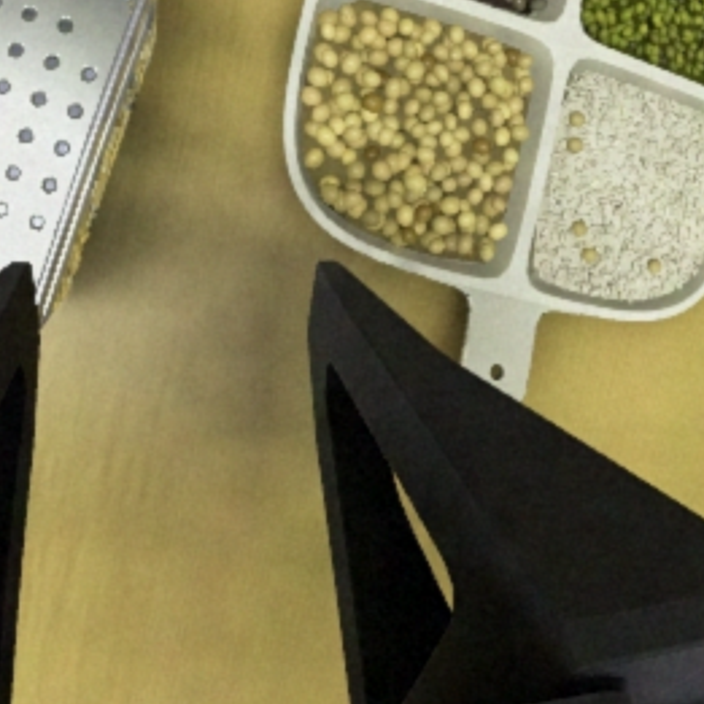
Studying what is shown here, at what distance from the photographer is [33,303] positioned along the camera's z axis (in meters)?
0.11

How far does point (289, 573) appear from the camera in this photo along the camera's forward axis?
27.6 cm

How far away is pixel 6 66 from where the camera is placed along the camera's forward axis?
0.21 m

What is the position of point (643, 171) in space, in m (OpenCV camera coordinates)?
(0.097, -0.057, 0.262)

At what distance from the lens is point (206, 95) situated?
0.782 feet

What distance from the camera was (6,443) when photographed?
0.328ft

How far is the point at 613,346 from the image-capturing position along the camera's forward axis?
288mm

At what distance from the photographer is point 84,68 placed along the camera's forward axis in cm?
21.8

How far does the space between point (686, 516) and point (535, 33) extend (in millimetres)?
209

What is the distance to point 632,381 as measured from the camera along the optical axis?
29.3 cm

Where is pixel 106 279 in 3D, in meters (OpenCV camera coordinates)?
(-0.073, -0.021, 0.243)

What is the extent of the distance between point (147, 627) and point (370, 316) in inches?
8.25

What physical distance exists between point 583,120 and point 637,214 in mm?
36
